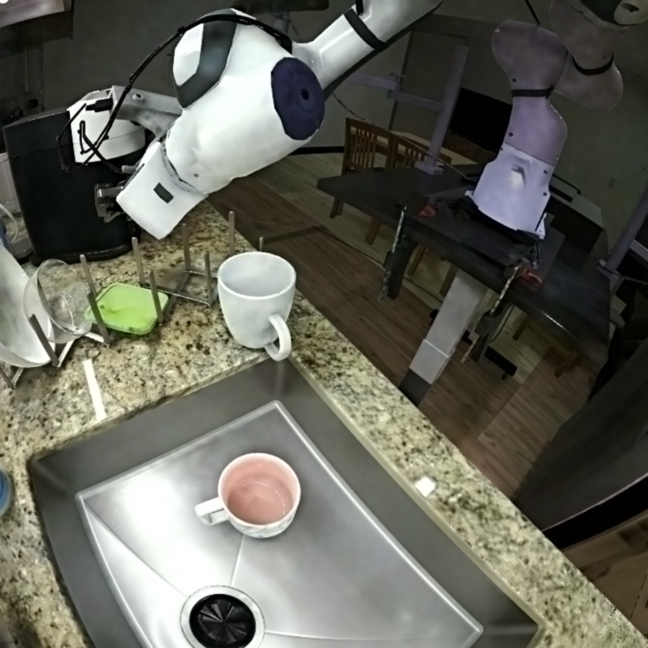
camera-to-point (296, 424) distance:
539 millimeters.
camera-to-point (99, 355) distance:
392 millimeters.
camera-to-clear container @ (61, 315) distance:
394 millimeters.
camera-to-patterned mug @ (254, 499) distance:
438 millimeters.
